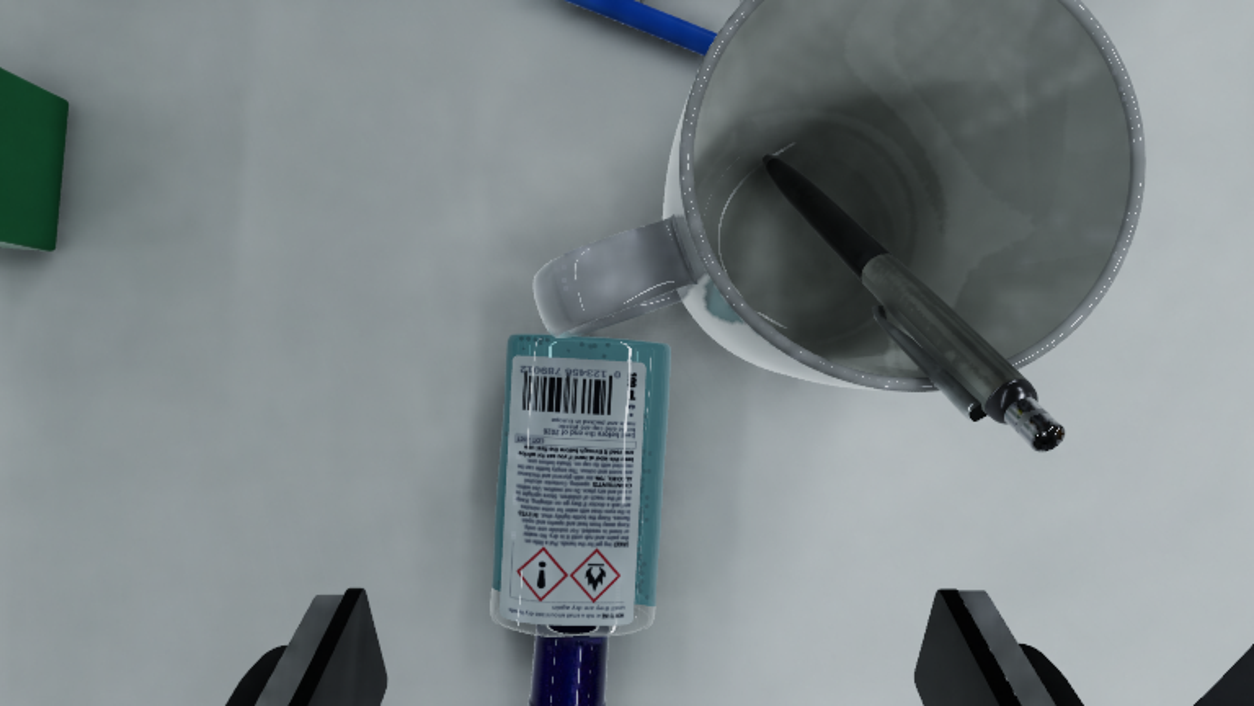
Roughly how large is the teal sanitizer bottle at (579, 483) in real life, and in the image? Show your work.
Actual span ≈ 8.5 cm
Edges: (570, 635), (589, 336)
Apparent span = √((589 - 570)² + (635 - 336)²) = 300 px
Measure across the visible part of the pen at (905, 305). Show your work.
Actual span ≈ 1.2 cm
Edges: (883, 328), (925, 286)
Apparent span = √((925 - 883)² + (328 - 286)²) = 59 px
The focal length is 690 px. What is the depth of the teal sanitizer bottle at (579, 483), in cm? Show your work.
Distance from the camera = focal length · actual span / apparent span = 690 · 8.5 / 300 = 19.6 cm
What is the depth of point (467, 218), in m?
0.225
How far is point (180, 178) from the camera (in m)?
0.221
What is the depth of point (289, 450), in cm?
22.2
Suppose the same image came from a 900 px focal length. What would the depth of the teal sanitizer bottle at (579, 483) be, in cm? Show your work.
Distance from the camera = focal length · actual span / apparent span = 900 · 8.5 / 300 = 25.5 cm
